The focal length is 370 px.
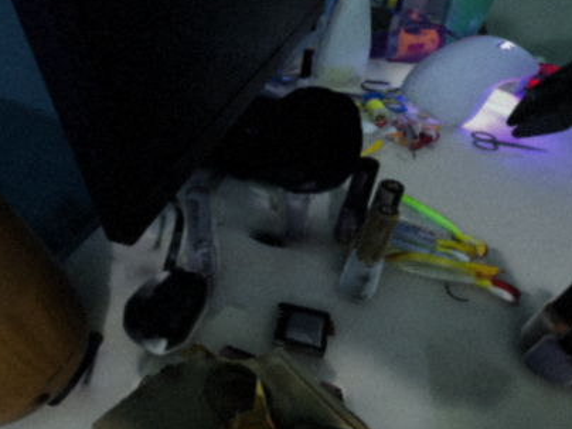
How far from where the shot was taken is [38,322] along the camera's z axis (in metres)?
0.18

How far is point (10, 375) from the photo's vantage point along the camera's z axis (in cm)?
17.4

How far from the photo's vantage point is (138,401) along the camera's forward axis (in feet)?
0.55

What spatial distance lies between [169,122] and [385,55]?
0.60 m

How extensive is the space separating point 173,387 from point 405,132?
457 mm

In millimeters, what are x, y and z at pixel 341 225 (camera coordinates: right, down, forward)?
(47, 10, 351)

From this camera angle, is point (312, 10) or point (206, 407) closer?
point (206, 407)

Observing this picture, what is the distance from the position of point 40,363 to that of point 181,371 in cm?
8.6

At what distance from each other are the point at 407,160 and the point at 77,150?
0.40 meters

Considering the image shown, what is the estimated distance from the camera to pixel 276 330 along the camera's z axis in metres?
0.28

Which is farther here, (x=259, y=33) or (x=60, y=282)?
(x=259, y=33)

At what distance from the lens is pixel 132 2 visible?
0.599ft

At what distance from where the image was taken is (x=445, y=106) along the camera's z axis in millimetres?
566

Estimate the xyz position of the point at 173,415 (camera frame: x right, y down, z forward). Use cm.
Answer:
(-5.2, 9.1, 16.0)

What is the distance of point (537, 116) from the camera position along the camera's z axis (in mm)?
484

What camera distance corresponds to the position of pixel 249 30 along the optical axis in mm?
350

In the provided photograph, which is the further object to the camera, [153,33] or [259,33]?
[259,33]
